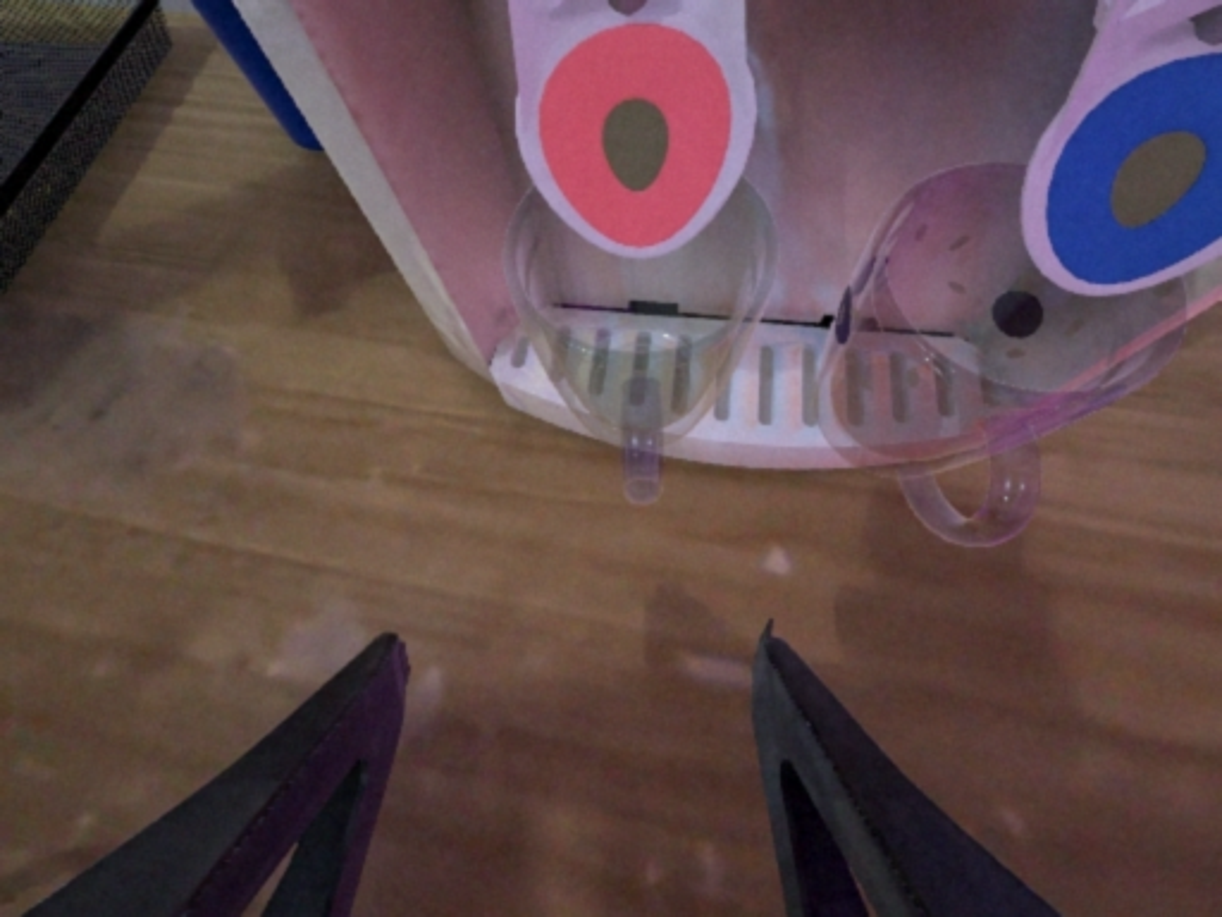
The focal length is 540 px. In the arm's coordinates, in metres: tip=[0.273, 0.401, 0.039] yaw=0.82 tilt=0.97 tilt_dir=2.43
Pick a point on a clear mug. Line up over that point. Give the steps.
Clear mug: at (917, 390)
Where the gripper would land: (609, 674)
Gap right in the image ≈ 0.082 m
Gap up in the image ≈ 0.067 m
Image right, in the arm's axes = (cos(yaw), sin(yaw)) = (cos(0.82), sin(0.82)) = (0.682, 0.731)
Image up, in the arm's axes = (-sin(yaw), cos(yaw)) = (-0.731, 0.682)
Move = gap right × image right + gap up × image up = 0.082 × (0.682, 0.731) + 0.067 × (-0.731, 0.682) = (0.007, 0.106) m
Goal = tip + move = (0.273, 0.401) + (0.007, 0.106) = (0.280, 0.507) m
Length of the move = √(0.007² + 0.106²) = 0.106 m
Lined up to begin with (within 0.02 m)? 0.106 ≥ 0.02, so no
